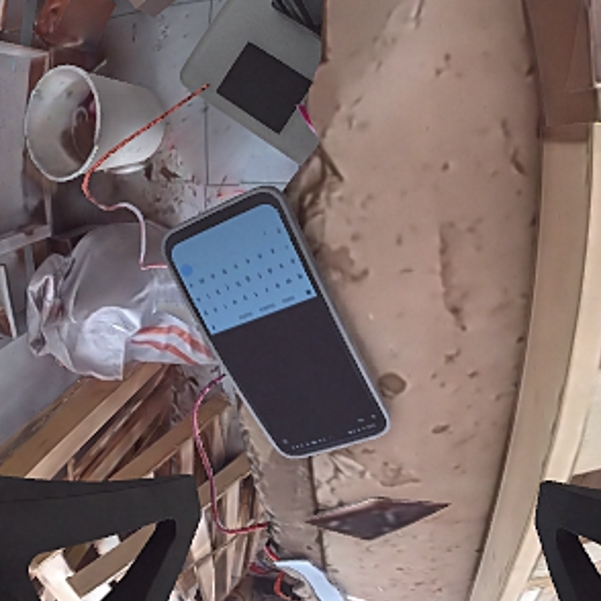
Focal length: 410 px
What's the camera's distance to the smartphone at [274, 289]? In cm, please. 22.7
Can you tell how far the spot at [111, 346] is from the camera? In cm, please. 107.9
Which is at a greater distance from the camera, the spot at [140, 460] or the spot at [583, 595]? spot at [140, 460]
From where the camera sits, does the spot at [166, 397] lie nearer than the spot at [342, 244]? Yes or no? no
